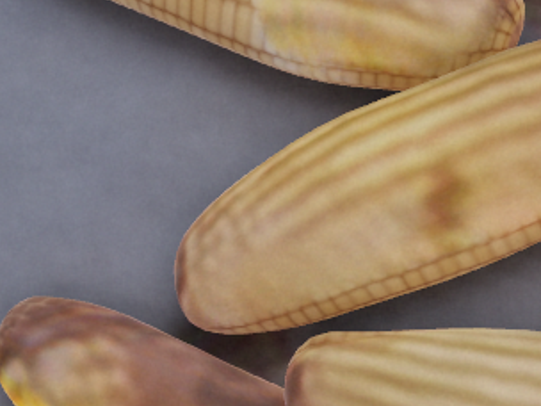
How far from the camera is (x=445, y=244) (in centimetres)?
29.9

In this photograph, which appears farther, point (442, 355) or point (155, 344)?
point (155, 344)

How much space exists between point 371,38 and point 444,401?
10.7cm

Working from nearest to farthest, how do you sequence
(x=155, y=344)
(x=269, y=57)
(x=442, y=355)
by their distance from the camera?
(x=442, y=355), (x=155, y=344), (x=269, y=57)

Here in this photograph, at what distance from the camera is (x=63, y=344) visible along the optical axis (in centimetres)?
31.3

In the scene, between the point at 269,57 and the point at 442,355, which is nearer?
the point at 442,355

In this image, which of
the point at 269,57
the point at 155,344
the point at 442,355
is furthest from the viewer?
the point at 269,57

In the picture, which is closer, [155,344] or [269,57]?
[155,344]

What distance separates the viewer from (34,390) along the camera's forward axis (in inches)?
12.31

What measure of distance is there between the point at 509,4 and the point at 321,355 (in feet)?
0.38

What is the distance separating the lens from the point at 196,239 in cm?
31.1

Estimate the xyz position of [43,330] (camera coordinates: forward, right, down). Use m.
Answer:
(0.317, -0.066, 0.037)

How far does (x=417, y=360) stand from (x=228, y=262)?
0.06 m

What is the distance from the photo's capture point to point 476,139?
29.6cm

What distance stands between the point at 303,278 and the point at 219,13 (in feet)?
0.28

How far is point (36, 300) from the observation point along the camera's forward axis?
0.33 meters

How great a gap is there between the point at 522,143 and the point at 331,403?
86mm

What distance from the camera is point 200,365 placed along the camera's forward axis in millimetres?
311

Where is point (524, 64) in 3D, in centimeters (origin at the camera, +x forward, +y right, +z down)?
(30.4, 7.0, -3.8)

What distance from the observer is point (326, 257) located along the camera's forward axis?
0.977ft

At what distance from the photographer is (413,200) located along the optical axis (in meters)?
0.29

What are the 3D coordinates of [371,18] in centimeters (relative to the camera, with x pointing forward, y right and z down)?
(31.8, 2.9, -5.3)

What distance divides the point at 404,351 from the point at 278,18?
0.10 m
